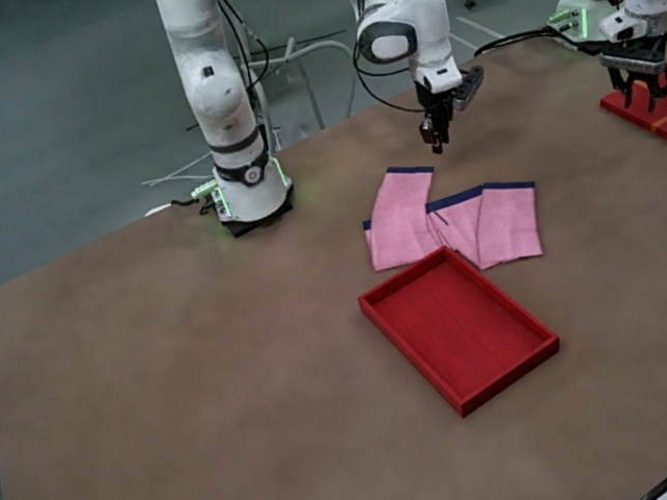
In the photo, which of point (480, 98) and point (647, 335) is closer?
point (647, 335)

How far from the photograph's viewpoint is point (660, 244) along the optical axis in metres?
1.308

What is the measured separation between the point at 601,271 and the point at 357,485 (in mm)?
602

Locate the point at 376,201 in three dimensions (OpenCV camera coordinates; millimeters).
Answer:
(97, -109, 1567)

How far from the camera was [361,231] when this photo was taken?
1514 mm

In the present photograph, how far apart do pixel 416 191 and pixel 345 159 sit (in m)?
0.237

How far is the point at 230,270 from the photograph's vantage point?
4.962 feet

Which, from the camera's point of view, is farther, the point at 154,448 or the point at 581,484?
the point at 154,448

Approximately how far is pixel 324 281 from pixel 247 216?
0.266m

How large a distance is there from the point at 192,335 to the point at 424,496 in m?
0.577

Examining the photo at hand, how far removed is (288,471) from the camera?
3.702 feet

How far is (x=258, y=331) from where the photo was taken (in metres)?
1.364

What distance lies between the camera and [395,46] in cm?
132.2

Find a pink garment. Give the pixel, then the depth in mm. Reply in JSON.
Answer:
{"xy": [485, 211], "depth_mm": 1462}

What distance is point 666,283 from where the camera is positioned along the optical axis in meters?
1.237

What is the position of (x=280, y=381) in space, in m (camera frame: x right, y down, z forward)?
(-0.094, 0.237, 1.264)

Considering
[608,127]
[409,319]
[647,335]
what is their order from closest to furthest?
[647,335] → [409,319] → [608,127]

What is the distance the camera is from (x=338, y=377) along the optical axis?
4.077ft

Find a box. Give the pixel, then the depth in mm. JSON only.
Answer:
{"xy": [479, 334], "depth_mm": 1238}
